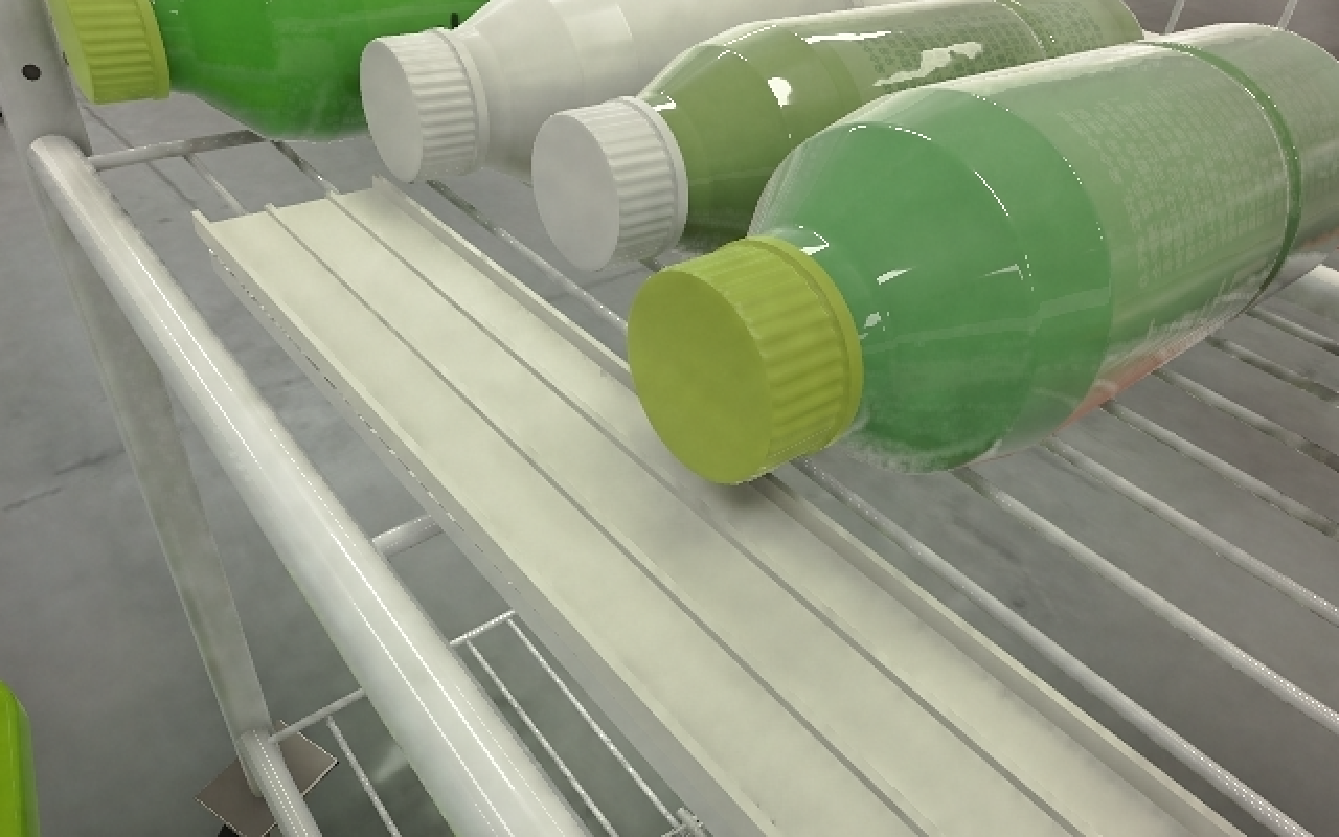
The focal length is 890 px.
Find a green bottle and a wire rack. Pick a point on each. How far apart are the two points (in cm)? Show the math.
Green bottle: pixel (992, 224), depth ≈ 11.7 cm
Wire rack: pixel (329, 557), depth ≈ 12.8 cm
Difference across the image ≈ 10.2 cm
Depth difference = 12.8 - 11.7 = 1.1 cm
Total distance = √(difference across the image² + depth difference²) = √(10.2² + 1.1²) = 10.3 cm
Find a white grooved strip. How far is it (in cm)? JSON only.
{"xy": [450, 528], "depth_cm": 13.4}
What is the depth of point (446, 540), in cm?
64.2
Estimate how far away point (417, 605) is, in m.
0.125
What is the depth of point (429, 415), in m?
0.148
